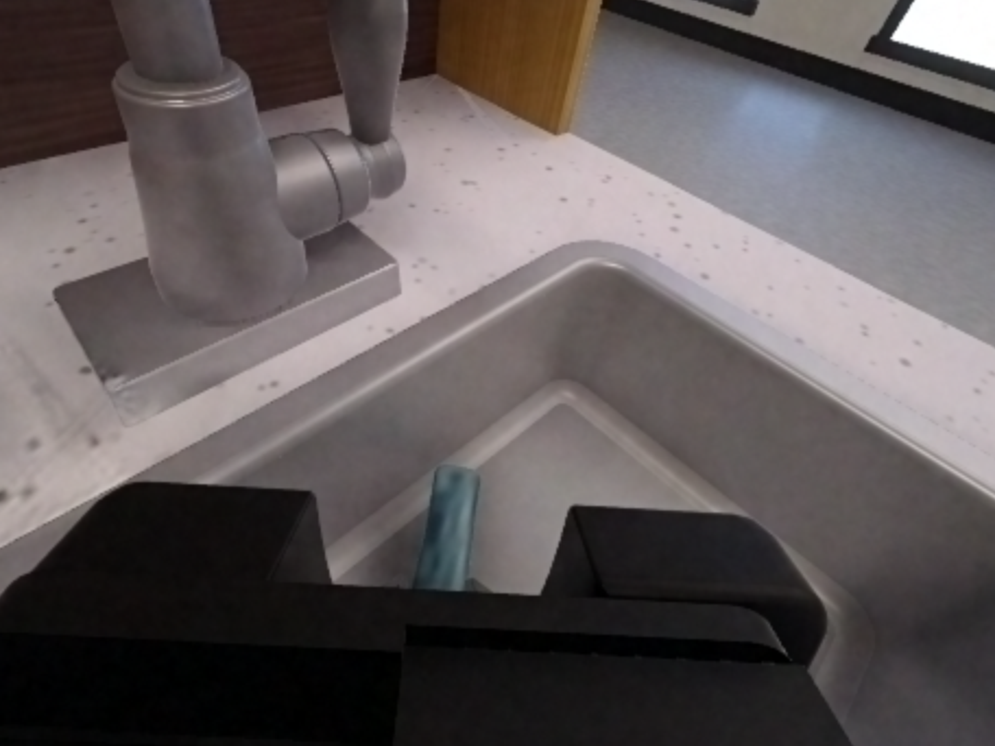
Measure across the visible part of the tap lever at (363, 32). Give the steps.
True size: about 2.0 cm
Endpoints: (329, 32), (405, 32)
Apparent size = 405 - 329 = 76 px
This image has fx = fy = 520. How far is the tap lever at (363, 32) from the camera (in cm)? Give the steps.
Distance = focal length * true size / apparent size = 520 * 2.0 / 76 = 13.7 cm
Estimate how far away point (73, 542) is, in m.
0.04
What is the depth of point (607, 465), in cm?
22.0
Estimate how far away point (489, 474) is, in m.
0.21
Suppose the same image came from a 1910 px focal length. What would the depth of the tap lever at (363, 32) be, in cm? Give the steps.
Distance = focal length * true size / apparent size = 1910 * 2.0 / 76 = 50.3 cm
